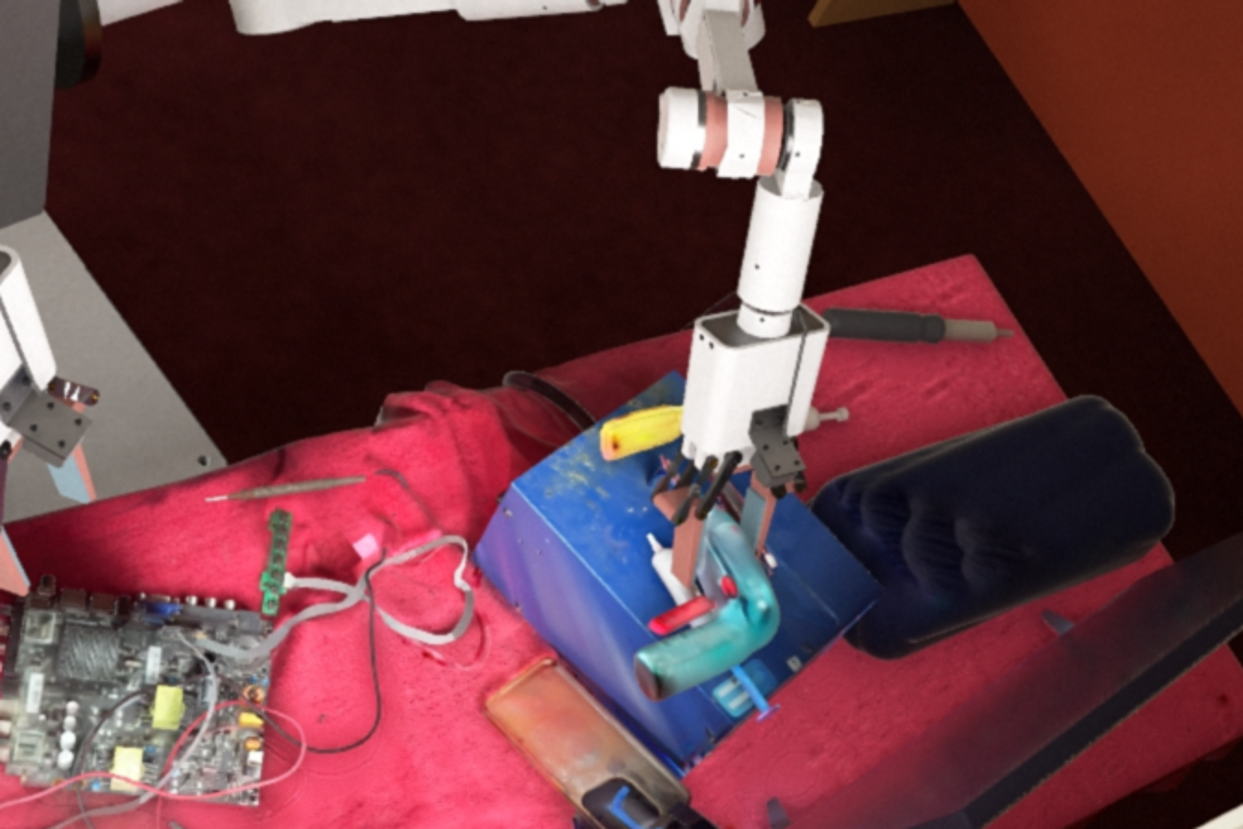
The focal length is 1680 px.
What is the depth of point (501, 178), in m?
2.567
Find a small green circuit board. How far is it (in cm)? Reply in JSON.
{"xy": [281, 582], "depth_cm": 129.4}
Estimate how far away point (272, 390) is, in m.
2.261
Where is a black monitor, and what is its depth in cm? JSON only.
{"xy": [1016, 756], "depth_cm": 97.9}
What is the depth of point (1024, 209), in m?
2.912
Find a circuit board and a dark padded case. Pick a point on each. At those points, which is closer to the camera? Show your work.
Circuit board: at (43, 706), depth ≈ 119.1 cm
Dark padded case: at (1062, 484), depth ≈ 146.4 cm
Comparison: 119.1 < 146.4
Closer: circuit board
